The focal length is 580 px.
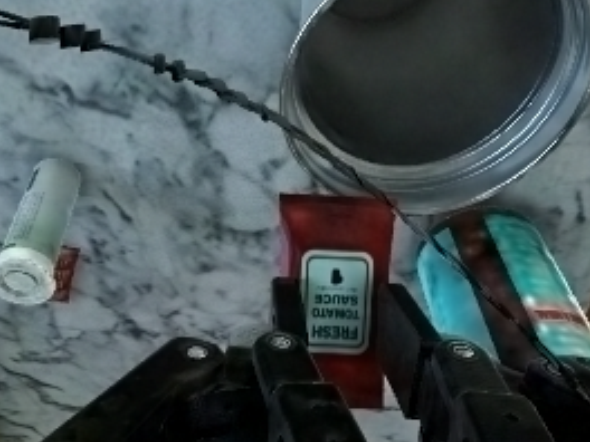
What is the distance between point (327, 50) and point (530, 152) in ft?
0.336

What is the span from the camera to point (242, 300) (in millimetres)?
440

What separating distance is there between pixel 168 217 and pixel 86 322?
0.457 feet

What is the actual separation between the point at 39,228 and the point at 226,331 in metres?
0.210

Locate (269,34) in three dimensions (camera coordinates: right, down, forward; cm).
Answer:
(-1.4, -9.5, 29.2)

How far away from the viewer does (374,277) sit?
0.173 meters

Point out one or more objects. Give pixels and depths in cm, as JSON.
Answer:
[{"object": "cup", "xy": [483, 70], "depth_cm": 23.2}, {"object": "small white tube", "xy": [48, 190], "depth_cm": 31.3}]

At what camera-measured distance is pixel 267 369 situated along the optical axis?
0.114m

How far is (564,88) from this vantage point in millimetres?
195

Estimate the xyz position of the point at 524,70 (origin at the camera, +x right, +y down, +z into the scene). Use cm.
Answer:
(7.9, -5.3, 20.9)

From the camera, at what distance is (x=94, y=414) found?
3.73 inches

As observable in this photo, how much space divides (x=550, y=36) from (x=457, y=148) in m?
0.049

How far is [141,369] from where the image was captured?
10.9cm

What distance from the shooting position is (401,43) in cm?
27.7

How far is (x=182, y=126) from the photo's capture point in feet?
1.070
